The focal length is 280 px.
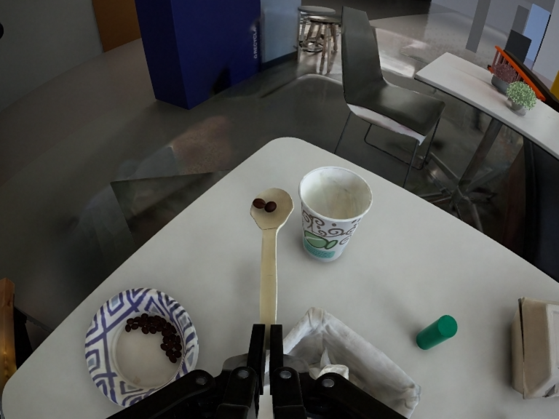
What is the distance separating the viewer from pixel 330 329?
9.65 inches

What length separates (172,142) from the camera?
1.792 m

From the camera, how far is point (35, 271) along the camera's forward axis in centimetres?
109.6

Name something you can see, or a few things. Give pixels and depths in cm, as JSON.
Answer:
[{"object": "coffee cup", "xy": [344, 204], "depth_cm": 38.0}, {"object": "bowl", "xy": [144, 364], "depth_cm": 28.5}, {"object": "spoon", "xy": [268, 292], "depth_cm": 16.9}, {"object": "green cylinder", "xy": [445, 329], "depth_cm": 26.1}]

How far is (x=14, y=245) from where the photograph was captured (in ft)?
3.892

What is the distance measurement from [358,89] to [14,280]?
213.6 cm

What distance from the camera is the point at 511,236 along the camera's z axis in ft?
3.713

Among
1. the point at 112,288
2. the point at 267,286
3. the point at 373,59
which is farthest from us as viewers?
the point at 373,59

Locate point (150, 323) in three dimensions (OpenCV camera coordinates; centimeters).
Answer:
(-16.6, 14.7, 31.5)

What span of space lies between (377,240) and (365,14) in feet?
4.461

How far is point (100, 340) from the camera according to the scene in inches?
10.96

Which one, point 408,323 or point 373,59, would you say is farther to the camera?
point 373,59

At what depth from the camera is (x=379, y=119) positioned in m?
1.205

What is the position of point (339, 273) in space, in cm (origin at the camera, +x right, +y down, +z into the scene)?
(8.4, 9.0, 37.8)

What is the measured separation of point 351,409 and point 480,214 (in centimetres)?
179.5

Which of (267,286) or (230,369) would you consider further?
(267,286)

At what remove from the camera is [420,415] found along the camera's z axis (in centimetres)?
24.6

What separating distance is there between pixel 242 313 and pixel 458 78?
1.193m
